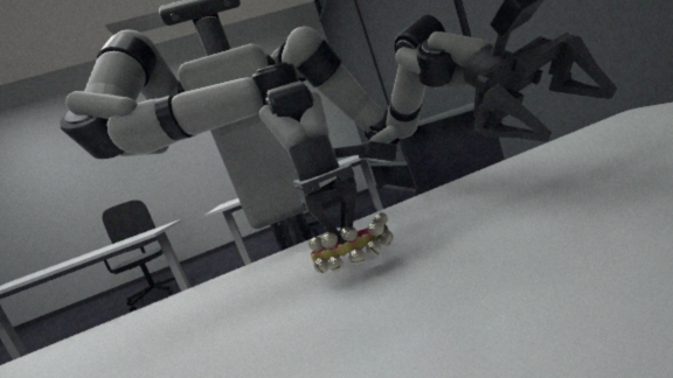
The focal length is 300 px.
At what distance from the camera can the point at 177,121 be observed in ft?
1.43

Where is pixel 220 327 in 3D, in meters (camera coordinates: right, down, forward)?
(-0.142, 0.170, 0.373)

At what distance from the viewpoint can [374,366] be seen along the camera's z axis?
8.61 inches

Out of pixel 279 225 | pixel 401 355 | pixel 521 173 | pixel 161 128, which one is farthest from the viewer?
pixel 279 225

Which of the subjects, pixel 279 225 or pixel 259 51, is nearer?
pixel 259 51

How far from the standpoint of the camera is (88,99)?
0.43 metres

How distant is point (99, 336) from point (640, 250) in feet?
2.31

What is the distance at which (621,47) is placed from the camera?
3.854 feet

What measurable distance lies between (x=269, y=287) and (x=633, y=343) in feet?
1.27

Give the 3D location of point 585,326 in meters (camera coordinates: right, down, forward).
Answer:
(0.158, 0.087, 0.188)

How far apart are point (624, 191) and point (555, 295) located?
21.8cm

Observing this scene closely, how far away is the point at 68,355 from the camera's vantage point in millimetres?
464

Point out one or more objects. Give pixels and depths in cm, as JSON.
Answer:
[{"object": "handbell", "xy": [323, 258], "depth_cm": 35.5}]

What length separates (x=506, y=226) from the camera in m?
0.36

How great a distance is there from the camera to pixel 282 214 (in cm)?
75.4

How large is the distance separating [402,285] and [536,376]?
155mm

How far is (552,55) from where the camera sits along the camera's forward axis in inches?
14.09

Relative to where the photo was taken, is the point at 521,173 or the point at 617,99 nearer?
the point at 521,173
